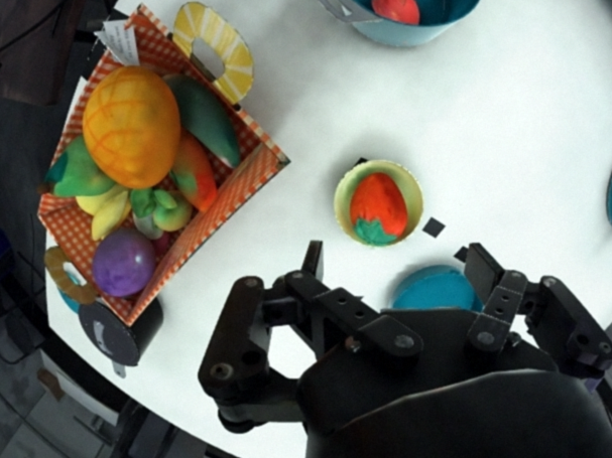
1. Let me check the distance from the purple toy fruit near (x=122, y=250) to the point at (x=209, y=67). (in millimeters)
Approximately 199 mm
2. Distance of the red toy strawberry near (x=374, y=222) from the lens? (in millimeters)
Approximately 226 mm
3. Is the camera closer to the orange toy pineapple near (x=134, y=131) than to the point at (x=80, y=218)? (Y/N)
Y
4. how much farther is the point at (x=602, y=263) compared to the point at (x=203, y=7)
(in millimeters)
Approximately 120 mm
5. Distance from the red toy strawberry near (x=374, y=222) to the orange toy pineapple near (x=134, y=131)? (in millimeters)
Approximately 191 mm
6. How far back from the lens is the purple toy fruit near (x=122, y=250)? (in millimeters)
Approximately 239 mm
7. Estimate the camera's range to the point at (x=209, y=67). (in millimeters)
Approximately 252 mm
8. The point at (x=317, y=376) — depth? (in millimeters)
Approximately 70 mm
